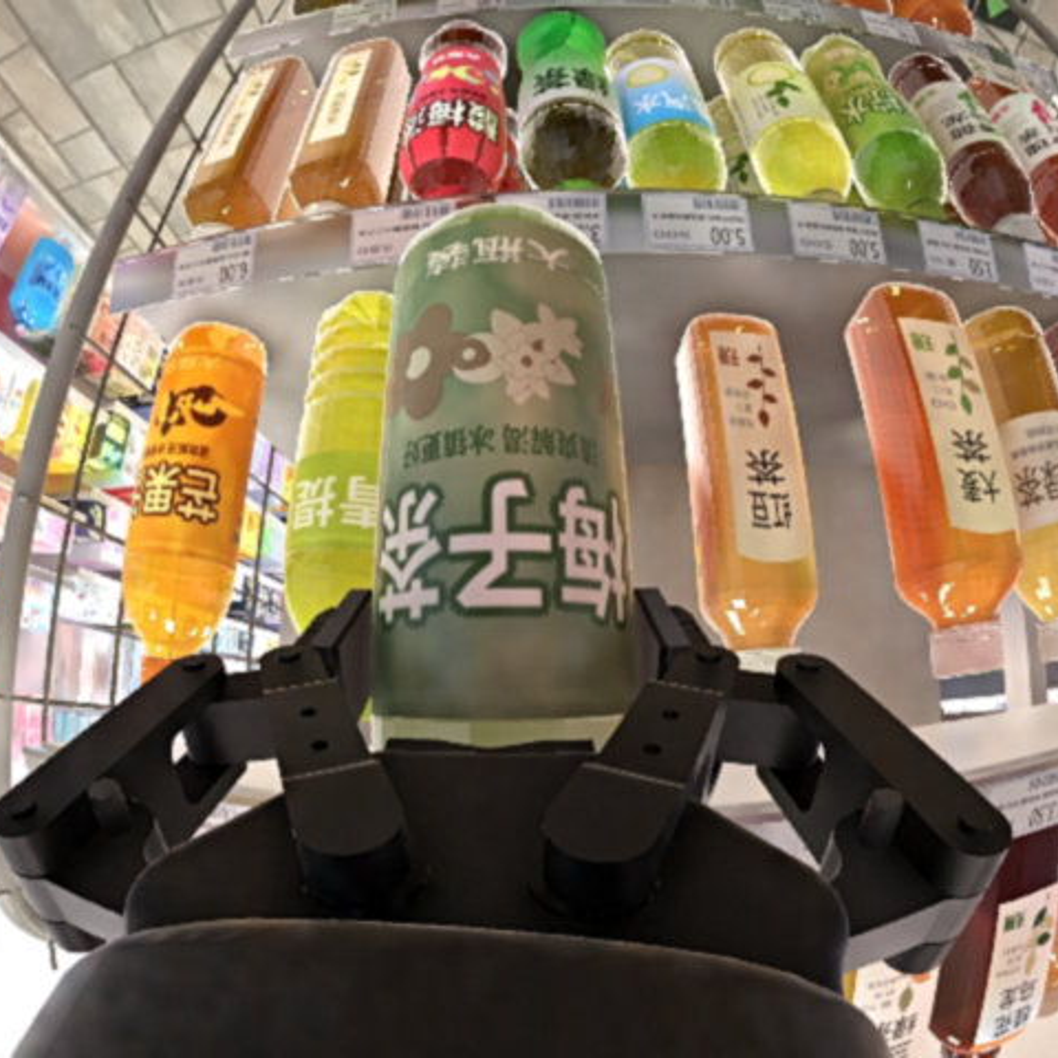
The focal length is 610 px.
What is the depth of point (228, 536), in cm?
28.7
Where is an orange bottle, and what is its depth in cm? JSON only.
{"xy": [942, 538], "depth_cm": 21.3}
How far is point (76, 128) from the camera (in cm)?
101.1
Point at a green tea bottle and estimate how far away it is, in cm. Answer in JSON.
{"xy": [560, 126], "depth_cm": 27.9}
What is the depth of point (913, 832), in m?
0.059
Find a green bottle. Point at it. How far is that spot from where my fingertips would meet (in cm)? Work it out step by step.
Where the fingertips would meet: pixel (503, 626), depth ≈ 15.3 cm
Green bottle: pixel (547, 605), depth ≈ 12.0 cm
Forward = object depth − fingertip depth = 12.0 − 15.3 = -3.3 cm
Right of the fingertips ≈ 0.8 cm
Down from the fingertips ≈ -1.0 cm
Straight-line distance = √(forward² + right² + down²) = √((-3.3)² + 0.8² + (-1.0)²) = 3.5 cm
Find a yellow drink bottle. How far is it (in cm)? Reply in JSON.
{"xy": [781, 150], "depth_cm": 28.3}
